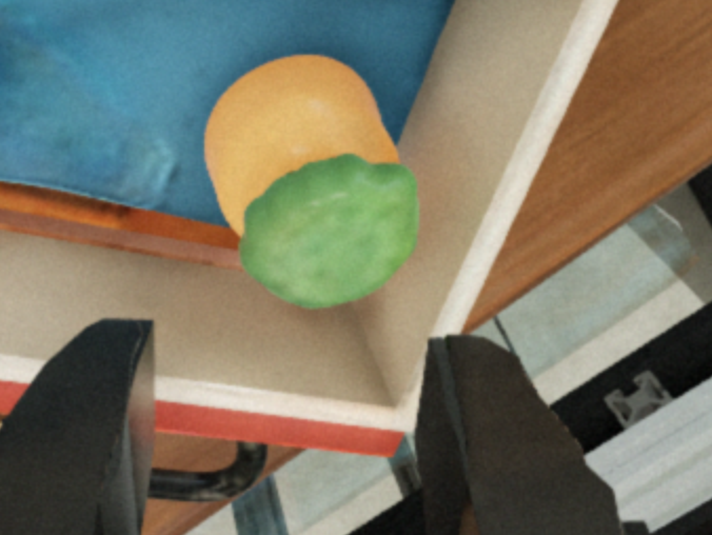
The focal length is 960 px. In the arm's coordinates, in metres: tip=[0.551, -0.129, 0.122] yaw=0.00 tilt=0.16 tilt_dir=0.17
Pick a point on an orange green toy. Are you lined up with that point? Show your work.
Orange green toy: pixel (281, 199)
Spot straight below the gripper: (250, 275)
Error right in the image ≈ 0.005 m
Error up in the image ≈ 0.016 m
Image right, in the arm's axes = (cos(yaw), sin(yaw)) = (cos(0.00), sin(0.00)) = (1.000, 0.000)
Image up, in the arm's axes = (-sin(yaw), cos(yaw)) = (0.000, 1.000)
Move = error right × image right + error up × image up = 0.005 × (1.000, 0.000) + 0.016 × (0.000, 1.000) = (0.005, 0.016) m
New position = tip + move = (0.551, -0.129) + (0.005, 0.016) = (0.556, -0.113) m
Distance to move = √(0.005² + 0.016²) = 0.017 m
Lined up (within 0.02 m)? 0.017 < 0.02, so yes
